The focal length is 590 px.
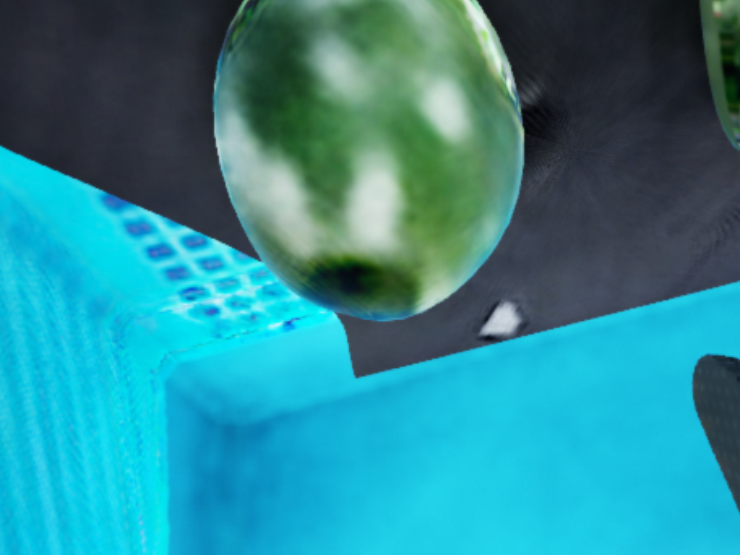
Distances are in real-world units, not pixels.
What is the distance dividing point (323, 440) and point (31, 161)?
136mm

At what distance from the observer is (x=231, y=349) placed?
0.691 ft

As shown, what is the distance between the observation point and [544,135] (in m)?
0.158

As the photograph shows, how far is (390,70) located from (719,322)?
186 mm

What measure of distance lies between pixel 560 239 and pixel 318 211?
11.2 centimetres

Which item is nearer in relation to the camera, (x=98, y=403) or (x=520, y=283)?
(x=98, y=403)

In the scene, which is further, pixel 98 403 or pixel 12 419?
pixel 98 403

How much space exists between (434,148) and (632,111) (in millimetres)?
87

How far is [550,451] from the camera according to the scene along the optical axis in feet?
0.670

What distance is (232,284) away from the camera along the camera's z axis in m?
0.187

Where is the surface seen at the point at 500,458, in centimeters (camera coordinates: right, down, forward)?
(4.7, 6.5, 20.8)

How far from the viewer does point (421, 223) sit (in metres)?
0.101

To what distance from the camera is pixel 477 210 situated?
108 millimetres

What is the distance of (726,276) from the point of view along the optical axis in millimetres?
215

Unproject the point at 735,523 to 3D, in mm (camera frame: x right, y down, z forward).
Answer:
(116, 78, 177)

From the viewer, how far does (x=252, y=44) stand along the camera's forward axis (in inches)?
4.03
